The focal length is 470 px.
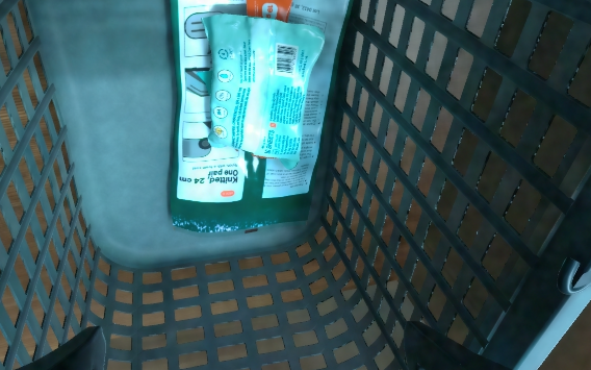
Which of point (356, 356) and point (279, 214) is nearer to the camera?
point (356, 356)

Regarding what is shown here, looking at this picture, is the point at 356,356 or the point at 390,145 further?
the point at 390,145

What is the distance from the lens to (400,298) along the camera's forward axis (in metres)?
0.36

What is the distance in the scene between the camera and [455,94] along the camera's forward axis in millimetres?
488

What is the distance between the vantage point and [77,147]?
372 mm

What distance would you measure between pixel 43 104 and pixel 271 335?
0.913ft

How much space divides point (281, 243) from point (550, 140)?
0.27m

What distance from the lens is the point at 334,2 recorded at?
335mm

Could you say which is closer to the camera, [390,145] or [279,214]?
[279,214]

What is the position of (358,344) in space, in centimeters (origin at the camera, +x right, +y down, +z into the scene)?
(5.5, 14.0, 42.3)

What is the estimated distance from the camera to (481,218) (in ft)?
1.65

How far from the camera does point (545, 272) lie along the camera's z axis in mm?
227

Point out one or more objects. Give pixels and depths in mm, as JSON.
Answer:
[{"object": "grey plastic basket", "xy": [110, 142], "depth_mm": 384}]

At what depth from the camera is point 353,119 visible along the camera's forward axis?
15.18 inches

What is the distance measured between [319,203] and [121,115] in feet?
0.72

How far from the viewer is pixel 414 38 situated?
16.99 inches

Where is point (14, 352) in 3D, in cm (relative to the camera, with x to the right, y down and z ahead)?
(-15.3, 9.1, 24.5)

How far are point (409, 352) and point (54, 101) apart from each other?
0.966 feet
